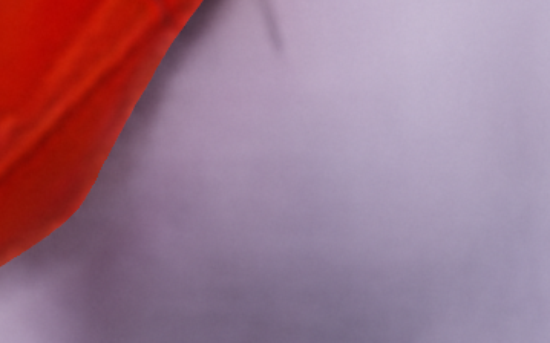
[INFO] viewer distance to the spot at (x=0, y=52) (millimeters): 199
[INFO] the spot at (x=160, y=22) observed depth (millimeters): 217
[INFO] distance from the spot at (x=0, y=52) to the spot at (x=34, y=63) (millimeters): 7
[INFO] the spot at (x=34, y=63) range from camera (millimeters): 203
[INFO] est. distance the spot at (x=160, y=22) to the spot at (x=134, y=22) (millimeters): 6
